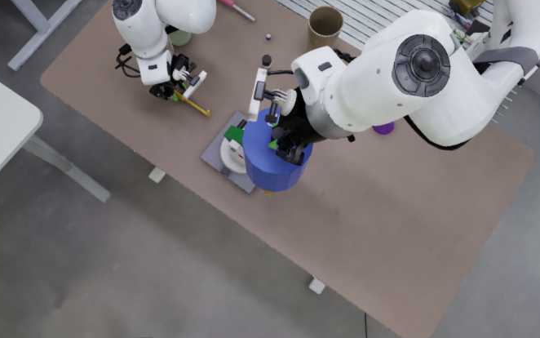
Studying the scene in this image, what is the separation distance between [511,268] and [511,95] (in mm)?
854

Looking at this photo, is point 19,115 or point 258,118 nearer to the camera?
point 258,118

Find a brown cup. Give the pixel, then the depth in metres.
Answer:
(325,32), 1.167 metres

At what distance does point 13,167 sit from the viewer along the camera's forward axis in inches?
78.87

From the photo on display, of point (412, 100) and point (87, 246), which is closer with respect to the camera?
point (412, 100)

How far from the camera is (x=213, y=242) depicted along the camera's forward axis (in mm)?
1942

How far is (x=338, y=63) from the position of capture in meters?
0.591

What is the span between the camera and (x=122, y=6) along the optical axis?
81.3cm

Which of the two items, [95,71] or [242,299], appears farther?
[242,299]

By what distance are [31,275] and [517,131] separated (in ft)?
8.062

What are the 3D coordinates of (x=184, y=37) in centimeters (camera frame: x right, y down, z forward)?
(-24.8, -37.8, 118.1)

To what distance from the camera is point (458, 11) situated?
1437 millimetres

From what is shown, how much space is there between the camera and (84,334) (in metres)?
1.815

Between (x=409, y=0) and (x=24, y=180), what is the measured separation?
1.901 meters

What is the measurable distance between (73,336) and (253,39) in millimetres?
1544

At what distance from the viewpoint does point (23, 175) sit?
1994 mm

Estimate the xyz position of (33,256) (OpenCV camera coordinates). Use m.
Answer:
(-1.137, 0.421, 1.895)

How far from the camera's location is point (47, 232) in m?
1.927
